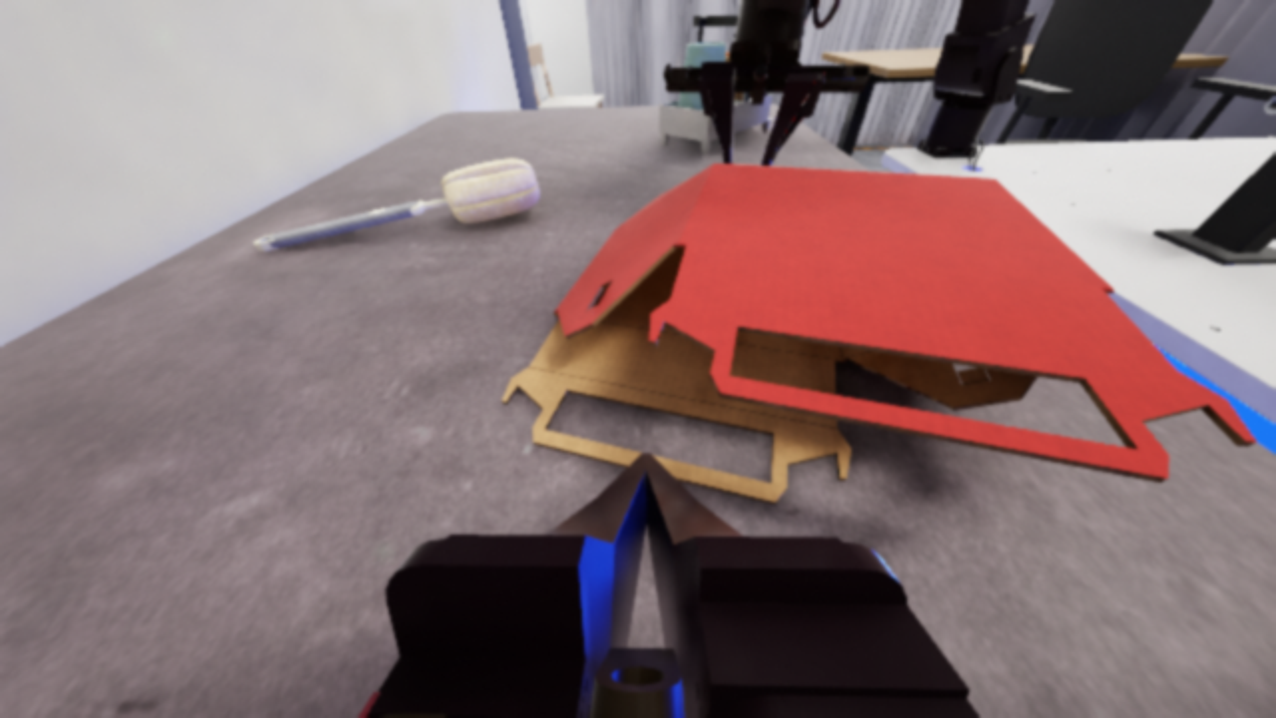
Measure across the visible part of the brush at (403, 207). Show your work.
Real size ≈ 28.2 cm
Opposite edges: (265, 235), (535, 181)
Apparent size = sqrt((535 - 265)^2 + (235 - 181)^2) = 275 px
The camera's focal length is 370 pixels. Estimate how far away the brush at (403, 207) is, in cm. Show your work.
Distance from the camera = focal length * real size / apparent size = 370 * 28.2 / 275 = 37.9 cm
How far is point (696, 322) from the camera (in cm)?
16.2
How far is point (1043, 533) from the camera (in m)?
0.161
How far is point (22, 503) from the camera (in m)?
0.185
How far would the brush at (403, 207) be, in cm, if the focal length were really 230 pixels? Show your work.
Distance from the camera = focal length * real size / apparent size = 230 * 28.2 / 275 = 23.6 cm
